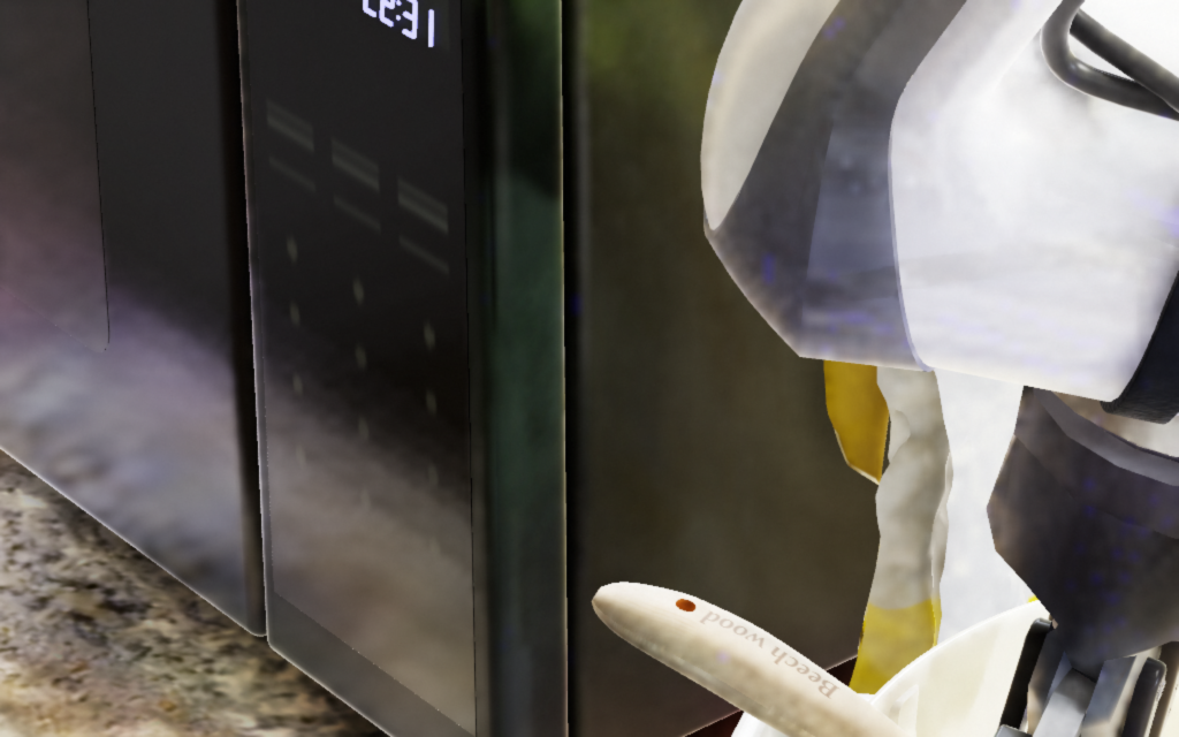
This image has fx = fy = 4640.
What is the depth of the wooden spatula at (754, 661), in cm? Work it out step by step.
True size ≈ 2.1 cm
Endpoints: (730, 703), (771, 634)
Size in the image = sqrt((771 - 730)^2 + (703 - 634)^2) = 80 px
Distance from the camera = focal length * true size / size in the image = 4640 * 2.1 / 80 = 121.8 cm
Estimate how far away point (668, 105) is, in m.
1.361
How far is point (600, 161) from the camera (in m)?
1.353
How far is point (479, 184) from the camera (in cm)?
133.3
